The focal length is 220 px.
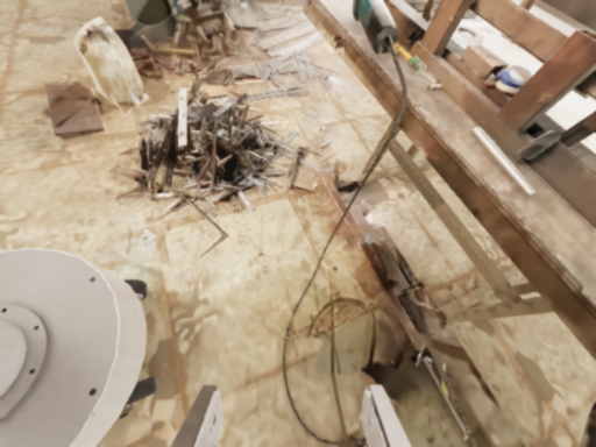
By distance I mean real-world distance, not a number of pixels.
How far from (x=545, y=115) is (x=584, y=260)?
0.25m

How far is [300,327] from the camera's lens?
2.919 ft

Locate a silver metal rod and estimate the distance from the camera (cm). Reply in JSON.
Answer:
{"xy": [505, 163], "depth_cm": 37.7}

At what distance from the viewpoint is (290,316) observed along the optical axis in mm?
894

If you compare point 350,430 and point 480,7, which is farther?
point 350,430

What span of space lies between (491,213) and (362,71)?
0.43 metres

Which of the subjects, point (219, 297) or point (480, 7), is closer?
point (480, 7)

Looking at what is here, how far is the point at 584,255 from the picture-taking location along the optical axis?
32.2cm

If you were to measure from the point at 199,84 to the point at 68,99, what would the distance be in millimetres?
804

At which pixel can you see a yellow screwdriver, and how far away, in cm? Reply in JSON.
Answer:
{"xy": [413, 64], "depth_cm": 49.9}

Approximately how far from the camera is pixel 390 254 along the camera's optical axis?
3.422ft

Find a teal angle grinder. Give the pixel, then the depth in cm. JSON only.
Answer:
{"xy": [373, 19], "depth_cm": 49.8}

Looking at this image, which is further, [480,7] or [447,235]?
[447,235]

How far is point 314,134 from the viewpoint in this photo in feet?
4.72

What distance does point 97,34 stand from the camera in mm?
966

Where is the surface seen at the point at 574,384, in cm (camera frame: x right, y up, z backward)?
(116.9, -68.2, -94.1)

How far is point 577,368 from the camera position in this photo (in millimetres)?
975

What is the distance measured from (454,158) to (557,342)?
1.27m

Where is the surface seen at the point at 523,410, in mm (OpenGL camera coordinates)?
(878, -728, -867)

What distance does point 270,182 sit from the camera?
3.961 feet
